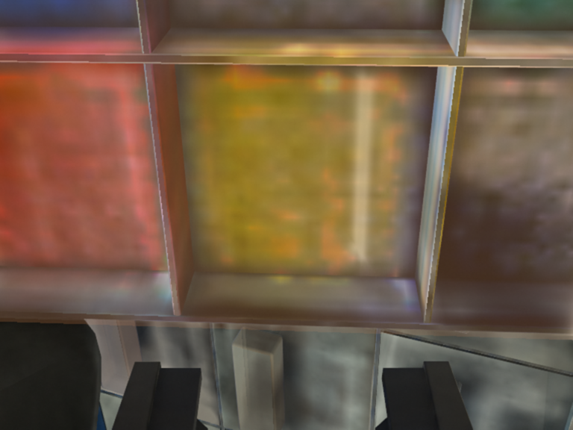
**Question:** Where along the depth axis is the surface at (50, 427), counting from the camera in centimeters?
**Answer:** 13.9 cm

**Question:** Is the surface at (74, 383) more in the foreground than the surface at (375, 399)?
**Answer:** yes

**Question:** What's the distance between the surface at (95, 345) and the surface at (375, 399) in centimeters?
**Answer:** 8.8 cm

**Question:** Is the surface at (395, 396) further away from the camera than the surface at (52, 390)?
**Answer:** no

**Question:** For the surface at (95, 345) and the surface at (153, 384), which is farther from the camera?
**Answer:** the surface at (95, 345)

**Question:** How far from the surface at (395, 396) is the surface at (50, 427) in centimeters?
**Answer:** 7.3 cm

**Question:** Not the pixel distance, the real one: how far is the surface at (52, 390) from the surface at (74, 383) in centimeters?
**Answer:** 0.8 cm

